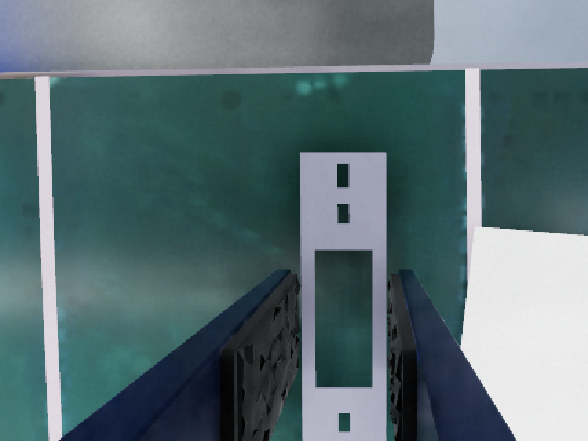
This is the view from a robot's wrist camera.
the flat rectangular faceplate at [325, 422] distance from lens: 116 mm.
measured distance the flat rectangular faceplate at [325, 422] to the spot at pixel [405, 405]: 60 mm.
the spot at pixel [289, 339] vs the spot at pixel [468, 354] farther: The spot at pixel [468, 354].
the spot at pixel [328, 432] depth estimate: 116 mm.
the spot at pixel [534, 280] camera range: 120 mm.
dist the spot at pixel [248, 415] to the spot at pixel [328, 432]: 53 mm.
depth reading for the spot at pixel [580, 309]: 118 mm.
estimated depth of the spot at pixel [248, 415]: 72 mm.
